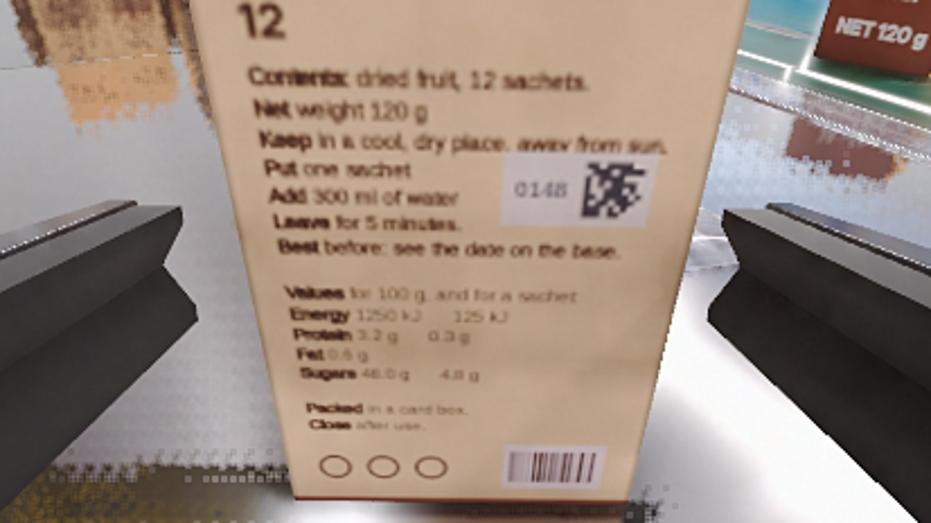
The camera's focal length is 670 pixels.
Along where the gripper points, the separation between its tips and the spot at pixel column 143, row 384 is 35 mm.
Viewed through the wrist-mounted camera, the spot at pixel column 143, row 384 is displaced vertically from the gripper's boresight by 46 mm down.
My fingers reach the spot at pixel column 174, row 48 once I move 191 mm left, 48 mm up and 380 mm forward.
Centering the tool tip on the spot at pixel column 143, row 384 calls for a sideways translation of 84 mm left.
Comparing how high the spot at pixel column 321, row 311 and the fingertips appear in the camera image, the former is lower.
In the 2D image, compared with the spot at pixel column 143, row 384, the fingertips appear higher.
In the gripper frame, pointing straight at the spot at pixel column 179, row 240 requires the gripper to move down.
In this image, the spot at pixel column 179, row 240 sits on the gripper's left.
